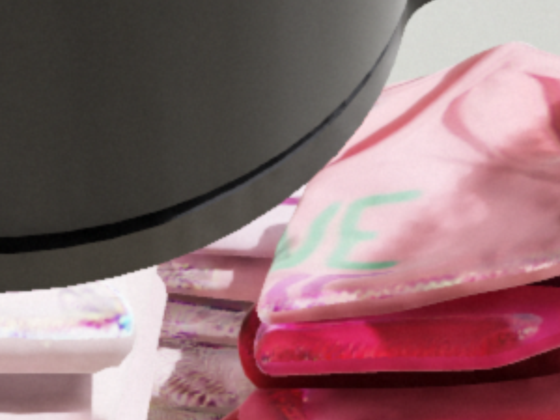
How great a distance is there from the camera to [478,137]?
75.5 centimetres

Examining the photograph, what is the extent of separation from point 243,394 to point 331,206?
15.2 centimetres

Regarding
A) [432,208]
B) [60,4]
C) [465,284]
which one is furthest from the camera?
[432,208]

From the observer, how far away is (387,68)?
1.114 ft

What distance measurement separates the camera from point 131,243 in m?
0.315

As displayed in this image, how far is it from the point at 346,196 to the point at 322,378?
6.9 centimetres

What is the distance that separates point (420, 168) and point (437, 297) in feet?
0.244

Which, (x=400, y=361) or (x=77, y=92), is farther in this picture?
(x=400, y=361)

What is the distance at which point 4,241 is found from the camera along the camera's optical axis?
311mm

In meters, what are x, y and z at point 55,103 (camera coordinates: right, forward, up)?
(-0.027, 0.291, 0.013)

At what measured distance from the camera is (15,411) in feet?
2.031

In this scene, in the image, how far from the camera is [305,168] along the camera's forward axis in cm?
32.7

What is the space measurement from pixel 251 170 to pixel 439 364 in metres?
0.368

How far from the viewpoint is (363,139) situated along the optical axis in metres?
0.778

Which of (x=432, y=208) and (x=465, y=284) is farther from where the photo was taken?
(x=432, y=208)

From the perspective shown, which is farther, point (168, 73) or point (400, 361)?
point (400, 361)

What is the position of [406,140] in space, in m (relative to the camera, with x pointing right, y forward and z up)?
(0.040, 0.766, 0.022)

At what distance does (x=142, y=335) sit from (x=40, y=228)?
455mm

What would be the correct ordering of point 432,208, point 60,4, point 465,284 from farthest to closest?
point 432,208
point 465,284
point 60,4

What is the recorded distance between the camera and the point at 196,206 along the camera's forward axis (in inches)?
12.44

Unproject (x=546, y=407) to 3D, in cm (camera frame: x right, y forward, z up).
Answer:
(7.6, 68.0, -5.6)

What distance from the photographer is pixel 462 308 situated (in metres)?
0.691
